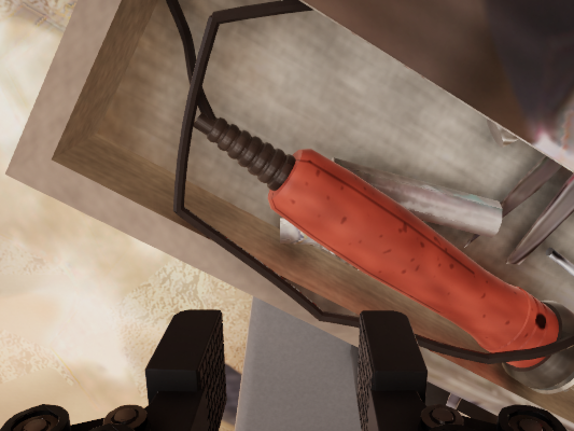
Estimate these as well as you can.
**Which one is more in the foreground, point (557, 422) or point (493, 357)?**
point (557, 422)

**If I'm looking through this camera, how far away is point (365, 266)? (Unit: millimetres)**
about 215 millimeters

**How far is it from point (267, 175) over to point (508, 429)? (Unit: millimetres)**
about 152 millimeters

**In this picture, how far from the camera is point (541, 387)? (Unit: millimetres)**
about 239 millimeters

